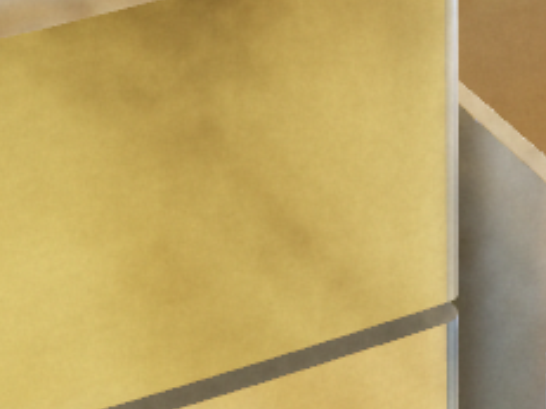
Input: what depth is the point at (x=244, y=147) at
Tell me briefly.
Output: 54.4cm or so.
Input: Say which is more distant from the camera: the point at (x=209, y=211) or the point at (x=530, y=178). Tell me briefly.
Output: That's the point at (x=530, y=178).
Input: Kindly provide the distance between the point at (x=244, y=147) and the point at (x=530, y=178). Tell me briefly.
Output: roughly 16.4cm
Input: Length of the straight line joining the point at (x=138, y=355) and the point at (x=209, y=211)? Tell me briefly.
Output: I get 6.1cm.
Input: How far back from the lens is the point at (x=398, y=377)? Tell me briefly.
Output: Around 62.2cm.
